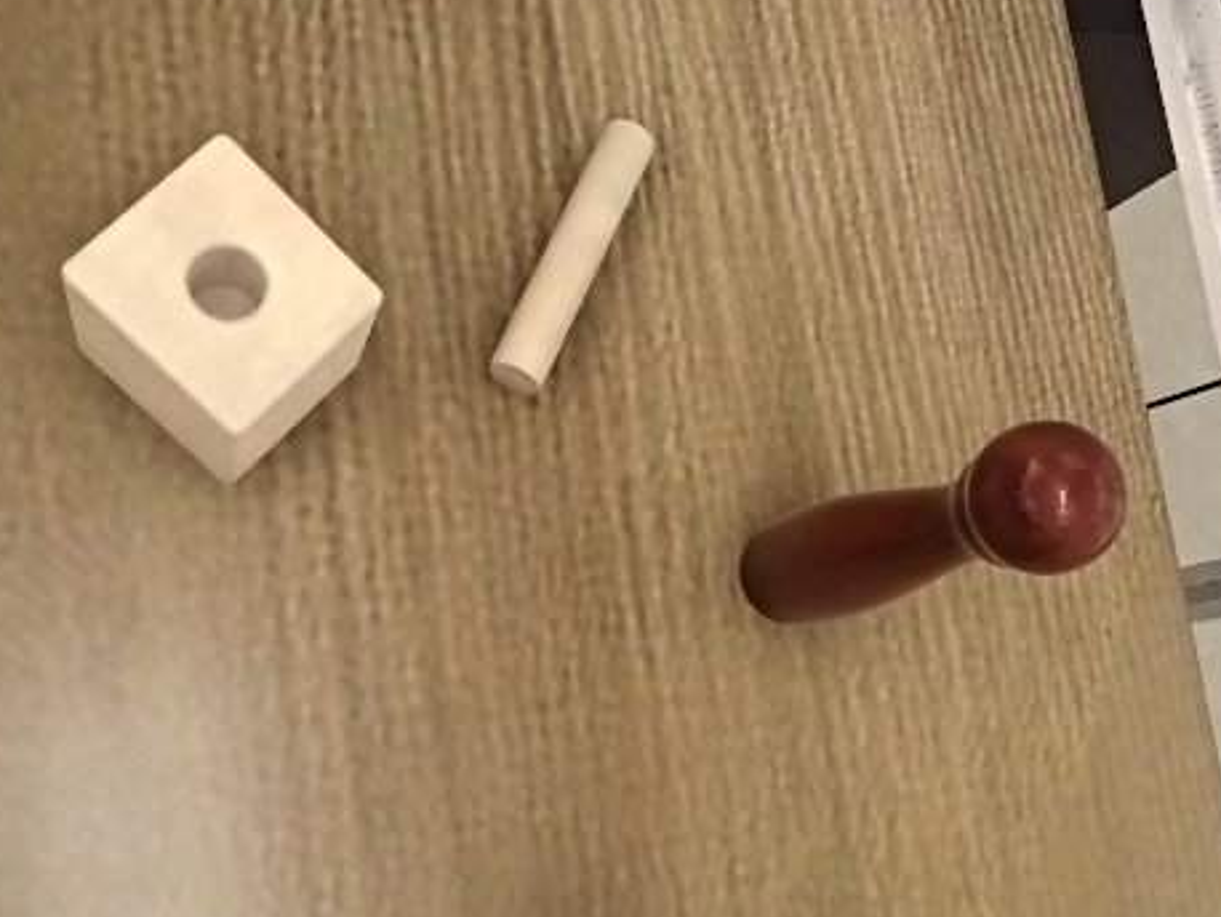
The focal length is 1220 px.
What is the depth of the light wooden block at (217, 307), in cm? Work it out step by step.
Physical size ≈ 3.7 cm
Opposite edges: (124, 213), (315, 405)
Size in the image = √((315 − 124)² + (405 − 213)²) = 271 px
Depth = focal length × physical size ÷ size in the image = 1220 × 3.7 ÷ 271 = 16.7 cm
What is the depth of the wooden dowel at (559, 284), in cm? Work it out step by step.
Physical size ≈ 4.9 cm
Opposite edges: (509, 387), (637, 125)
Size in the image = √((637 − 509)² + (387 − 125)²) = 292 px
Depth = focal length × physical size ÷ size in the image = 1220 × 4.9 ÷ 292 = 20.5 cm
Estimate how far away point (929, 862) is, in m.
0.20
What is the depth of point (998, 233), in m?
0.23
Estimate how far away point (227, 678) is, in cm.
17.7
